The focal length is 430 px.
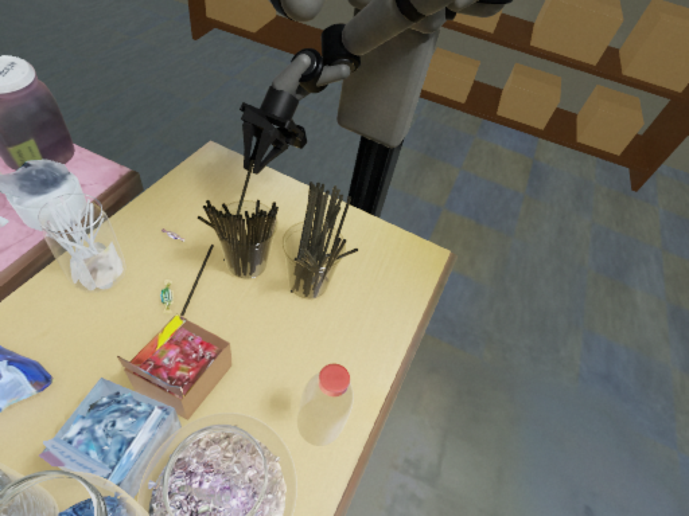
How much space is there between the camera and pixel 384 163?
1.205 metres

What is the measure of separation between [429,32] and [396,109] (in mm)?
180

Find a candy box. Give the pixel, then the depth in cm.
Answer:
(159, 394), 60.9 cm

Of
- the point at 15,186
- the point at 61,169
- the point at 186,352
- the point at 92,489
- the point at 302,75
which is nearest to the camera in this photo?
the point at 92,489

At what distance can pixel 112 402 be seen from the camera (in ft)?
1.896

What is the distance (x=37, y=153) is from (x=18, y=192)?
0.131 meters

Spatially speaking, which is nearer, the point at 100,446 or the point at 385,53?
the point at 100,446

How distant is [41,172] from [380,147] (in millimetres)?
785

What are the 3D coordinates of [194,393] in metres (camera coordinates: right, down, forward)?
(-0.213, 0.192, 0.612)

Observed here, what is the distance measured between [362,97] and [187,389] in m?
0.703

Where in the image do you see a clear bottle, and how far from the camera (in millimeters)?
[327, 413], 548 millimeters

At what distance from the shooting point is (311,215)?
0.737m

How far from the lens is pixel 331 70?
710mm

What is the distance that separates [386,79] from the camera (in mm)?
914

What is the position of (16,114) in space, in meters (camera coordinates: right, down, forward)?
(-0.600, -0.262, 0.789)

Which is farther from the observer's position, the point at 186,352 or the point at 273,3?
the point at 273,3

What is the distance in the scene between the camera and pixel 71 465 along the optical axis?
1.561 feet

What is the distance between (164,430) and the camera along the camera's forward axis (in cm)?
57.8

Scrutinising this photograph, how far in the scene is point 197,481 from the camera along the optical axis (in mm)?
548

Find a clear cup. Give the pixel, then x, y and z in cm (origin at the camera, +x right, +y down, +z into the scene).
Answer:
(303, 285), at (-7.3, 4.9, 76.3)
